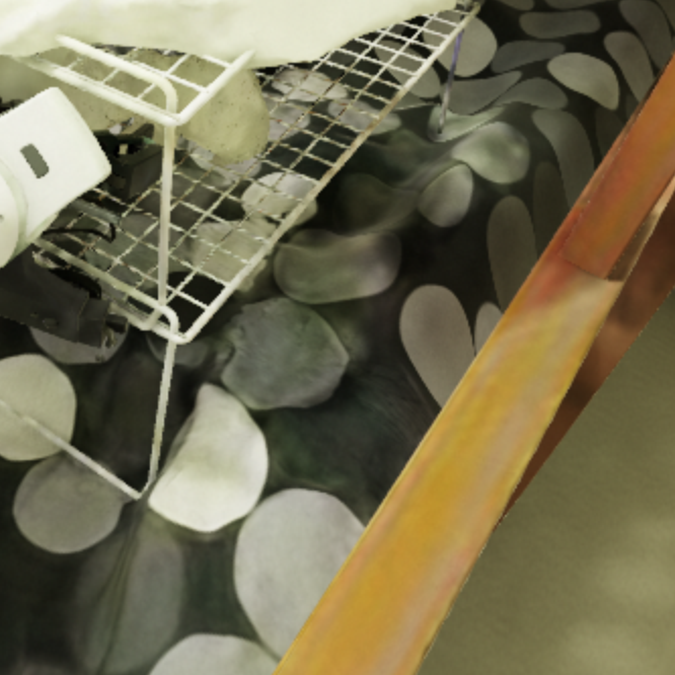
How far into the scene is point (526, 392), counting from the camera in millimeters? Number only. 696
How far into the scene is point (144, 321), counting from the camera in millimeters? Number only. 623
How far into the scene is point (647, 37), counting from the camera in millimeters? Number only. 1285
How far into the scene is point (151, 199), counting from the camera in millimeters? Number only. 901
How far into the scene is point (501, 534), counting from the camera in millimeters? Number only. 1693
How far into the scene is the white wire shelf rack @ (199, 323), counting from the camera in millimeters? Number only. 627
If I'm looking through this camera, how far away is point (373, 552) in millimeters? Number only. 596
